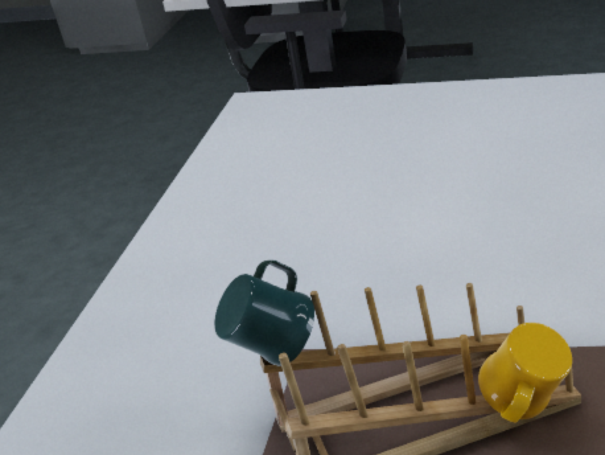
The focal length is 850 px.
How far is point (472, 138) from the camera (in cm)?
143.6
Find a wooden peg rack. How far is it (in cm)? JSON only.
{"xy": [317, 423], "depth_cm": 78.1}
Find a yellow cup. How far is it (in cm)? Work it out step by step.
Position in the image: (533, 361)
Edges: (493, 408), (559, 334)
Span in the image = √((559 - 493)² + (408 - 334)²) = 99 px
Physical span ≈ 9.7 cm
Depth = focal length · physical span / span in the image = 850 · 9.7 / 99 = 83.3 cm
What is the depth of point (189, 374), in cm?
100.1
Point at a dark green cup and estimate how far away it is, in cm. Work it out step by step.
Position in the image: (274, 312)
Edges: (225, 288), (311, 330)
Span in the image = √((311 - 225)² + (330 - 288)²) = 96 px
Physical span ≈ 9.4 cm
Depth = focal length · physical span / span in the image = 850 · 9.4 / 96 = 83.2 cm
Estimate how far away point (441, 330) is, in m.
1.020
